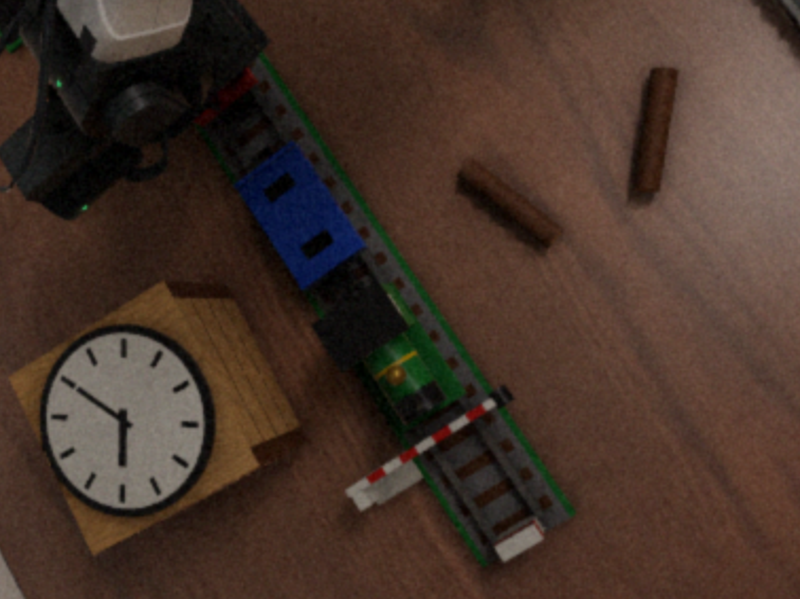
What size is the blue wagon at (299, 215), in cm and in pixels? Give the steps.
Physical span ≈ 12.6 cm
Edge pixels: (257, 152), (347, 287)
Apparent span = √((347 − 257)² + (287 − 152)²) = 162 px
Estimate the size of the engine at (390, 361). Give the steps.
Physical span ≈ 10.9 cm
Edge pixels: (343, 292), (427, 416)
Apparent span = √((427 − 343)² + (416 − 292)²) = 150 px
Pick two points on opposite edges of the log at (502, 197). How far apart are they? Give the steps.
Physical span ≈ 8.5 cm
Edge pixels: (463, 166), (555, 239)
Apparent span = √((555 − 463)² + (239 − 166)²) = 117 px
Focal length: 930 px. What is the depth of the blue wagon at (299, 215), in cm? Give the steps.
Depth = focal length × physical span / apparent span = 930 × 12.6 / 162 = 72.3 cm
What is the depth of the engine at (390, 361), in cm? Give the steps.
Depth = focal length × physical span / apparent span = 930 × 10.9 / 150 = 67.6 cm
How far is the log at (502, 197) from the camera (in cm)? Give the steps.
Depth = focal length × physical span / apparent span = 930 × 8.5 / 117 = 67.6 cm
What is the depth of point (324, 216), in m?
0.683
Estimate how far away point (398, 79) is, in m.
0.718
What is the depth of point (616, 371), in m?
0.667
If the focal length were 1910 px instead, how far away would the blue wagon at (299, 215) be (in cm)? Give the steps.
Depth = focal length × physical span / apparent span = 1910 × 12.6 / 162 = 148.6 cm
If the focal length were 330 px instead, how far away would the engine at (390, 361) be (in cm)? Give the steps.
Depth = focal length × physical span / apparent span = 330 × 10.9 / 150 = 24.0 cm
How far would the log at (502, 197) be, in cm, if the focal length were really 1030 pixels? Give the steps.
Depth = focal length × physical span / apparent span = 1030 × 8.5 / 117 = 74.8 cm
